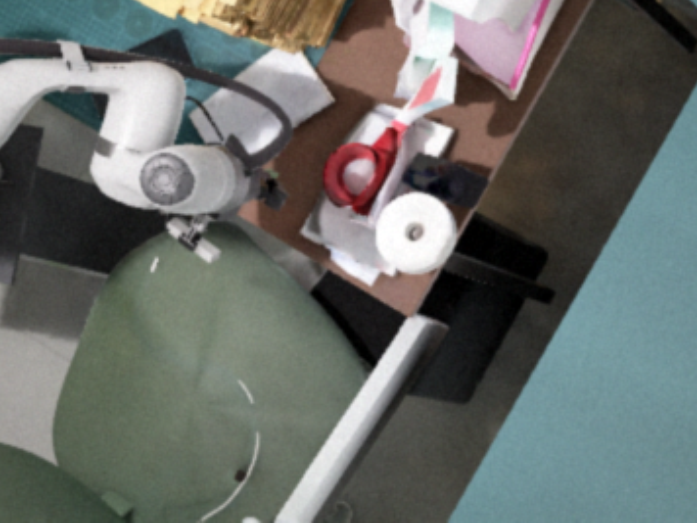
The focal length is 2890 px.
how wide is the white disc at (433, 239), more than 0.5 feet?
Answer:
No
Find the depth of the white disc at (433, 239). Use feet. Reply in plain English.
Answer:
Roughly 13.0 feet from the viewpoint.
